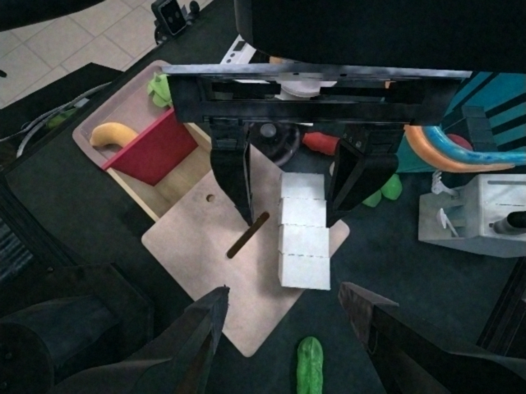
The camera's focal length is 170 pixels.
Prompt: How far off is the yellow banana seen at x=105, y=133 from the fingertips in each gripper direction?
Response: 26.4cm to the left, 14.9cm up and 17.9cm forward, relative to the hand.

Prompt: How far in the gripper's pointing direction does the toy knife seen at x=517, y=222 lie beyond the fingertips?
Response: The toy knife seen at x=517, y=222 is 2.8cm ahead.

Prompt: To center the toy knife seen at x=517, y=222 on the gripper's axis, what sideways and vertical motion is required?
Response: To center the toy knife seen at x=517, y=222 on the tool axis, the gripper moves 18.3cm to the right and 3.7cm up.

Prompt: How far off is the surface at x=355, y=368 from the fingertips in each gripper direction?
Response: 11.4cm to the right, 18.5cm down and 11.8cm forward in the hand's frame.

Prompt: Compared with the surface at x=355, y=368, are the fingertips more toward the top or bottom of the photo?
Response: The fingertips are closer to the top edge than the surface at x=355, y=368.

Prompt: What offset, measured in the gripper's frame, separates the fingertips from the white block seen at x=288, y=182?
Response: Travel 0.8cm to the right, 6.8cm up and 4.0cm forward.

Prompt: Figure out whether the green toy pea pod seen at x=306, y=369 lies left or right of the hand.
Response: Right, I think.

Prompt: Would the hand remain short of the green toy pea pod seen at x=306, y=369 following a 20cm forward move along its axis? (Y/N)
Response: N

